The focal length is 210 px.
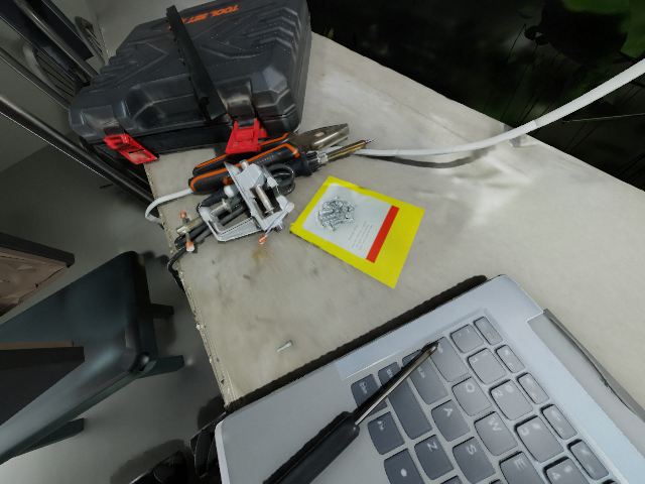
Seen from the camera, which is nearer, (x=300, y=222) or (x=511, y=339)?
(x=511, y=339)

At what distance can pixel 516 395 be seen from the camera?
4.74 inches

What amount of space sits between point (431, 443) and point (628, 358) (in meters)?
0.14

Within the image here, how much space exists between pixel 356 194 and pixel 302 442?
204 mm

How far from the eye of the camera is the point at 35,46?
0.64m

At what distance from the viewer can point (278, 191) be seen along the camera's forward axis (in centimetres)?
19.4

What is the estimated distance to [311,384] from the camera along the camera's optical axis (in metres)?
0.14

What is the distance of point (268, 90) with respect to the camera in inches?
8.48

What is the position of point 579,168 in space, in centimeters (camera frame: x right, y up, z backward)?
(23.3, 6.6, -18.6)

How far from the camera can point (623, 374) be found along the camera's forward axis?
5.09 inches

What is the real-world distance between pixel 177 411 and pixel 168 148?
79.7 centimetres

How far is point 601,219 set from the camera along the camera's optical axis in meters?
0.17

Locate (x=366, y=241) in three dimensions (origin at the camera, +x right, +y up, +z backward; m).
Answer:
(0.041, 0.000, -0.192)

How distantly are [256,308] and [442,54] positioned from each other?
5.667 feet

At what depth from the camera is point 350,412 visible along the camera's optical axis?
0.438 ft

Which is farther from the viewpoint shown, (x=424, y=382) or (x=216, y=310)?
(x=216, y=310)

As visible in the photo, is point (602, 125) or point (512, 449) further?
point (602, 125)
